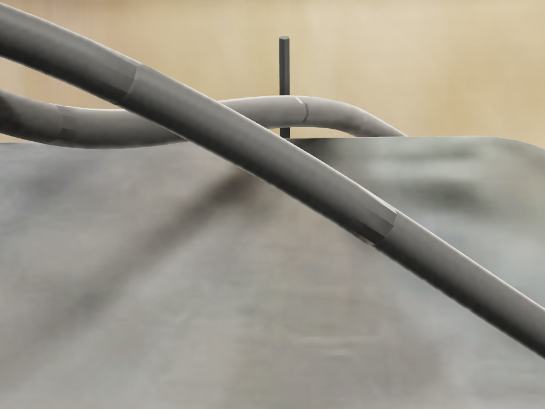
please estimate depth for the loose cord at (110,133)
(in inches)
Answer:
I'd estimate 8.7 inches.
What's the z-distance of the spot at pixel (235,374) from the camera (inches)?
Answer:
9.9 inches, roughly.
Quick sanity check: the spot at pixel (347,357) more than 4.5 inches out from the camera? (yes/no)
Answer:
Yes.
The loose cord at (110,133) and the spot at pixel (414,361): distance (inches)?
Answer:
approx 2.4 inches
